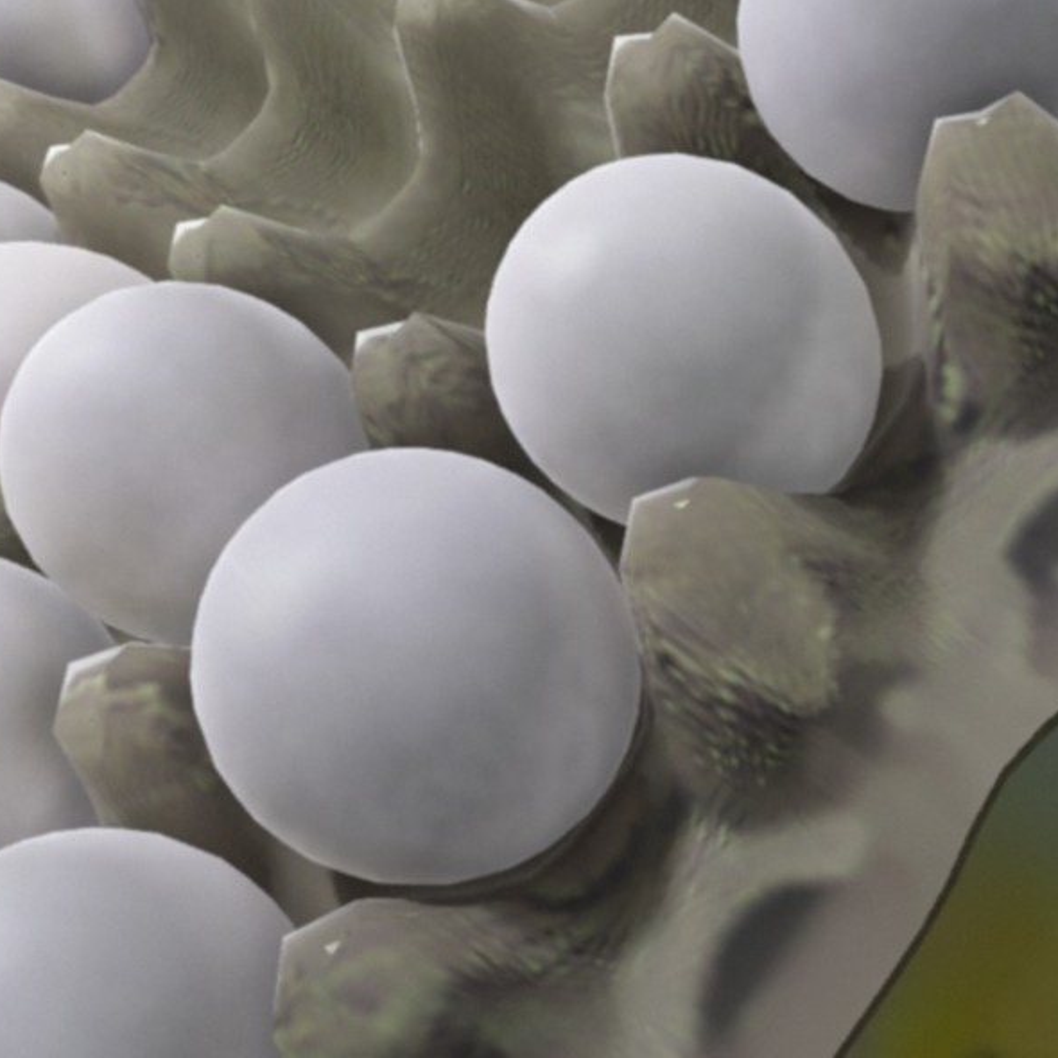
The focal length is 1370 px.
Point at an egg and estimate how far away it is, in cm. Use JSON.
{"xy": [354, 621], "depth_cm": 12.0}
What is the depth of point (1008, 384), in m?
0.14
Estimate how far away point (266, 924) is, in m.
0.13
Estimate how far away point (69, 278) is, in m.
0.20
